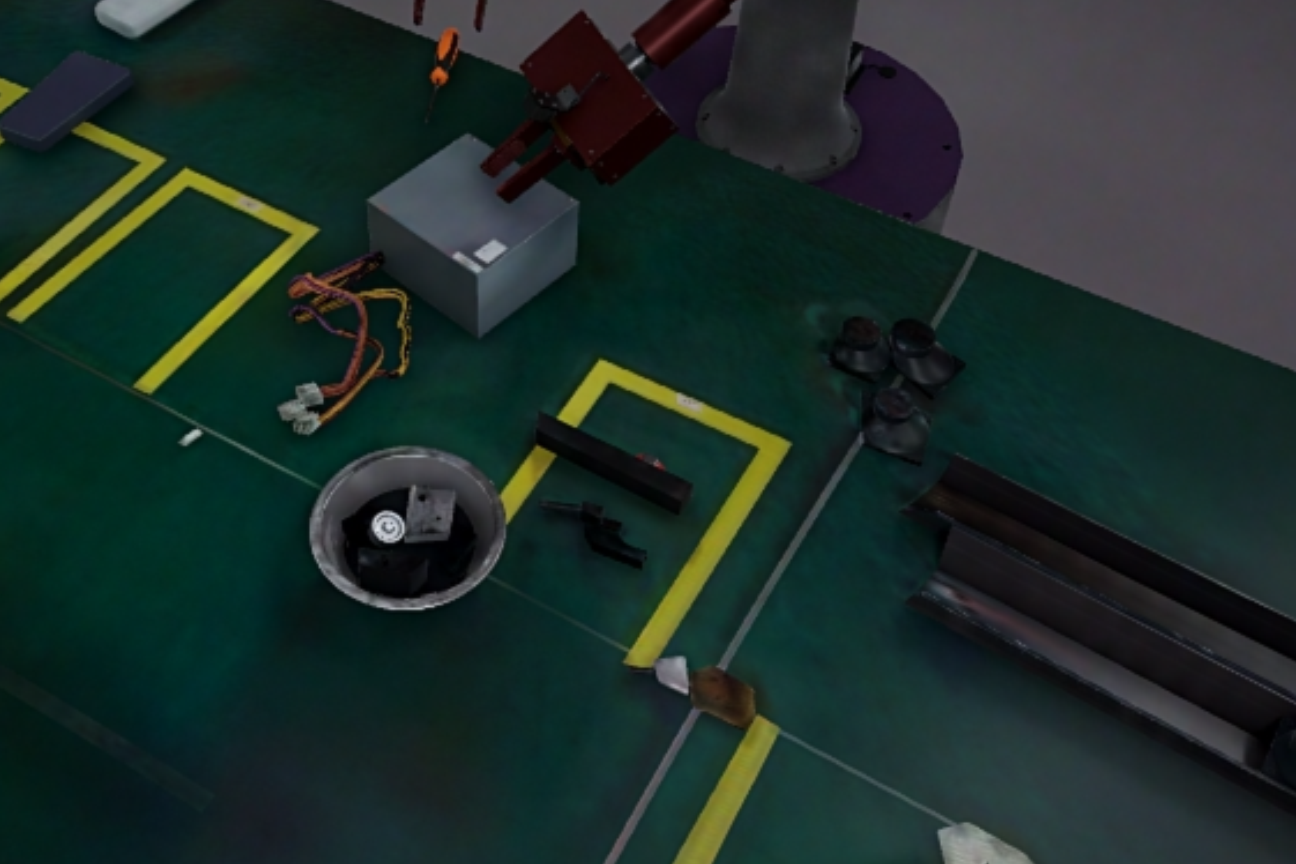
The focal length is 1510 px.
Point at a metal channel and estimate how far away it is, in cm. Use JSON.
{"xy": [1038, 617], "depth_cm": 121.9}
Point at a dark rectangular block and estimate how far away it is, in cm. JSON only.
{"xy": [31, 121], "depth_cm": 168.4}
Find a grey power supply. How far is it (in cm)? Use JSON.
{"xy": [477, 269], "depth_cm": 140.6}
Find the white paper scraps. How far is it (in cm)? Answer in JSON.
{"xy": [964, 842], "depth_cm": 109.7}
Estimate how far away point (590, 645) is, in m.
1.222
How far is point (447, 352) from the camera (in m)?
1.451
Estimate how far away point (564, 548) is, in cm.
128.8
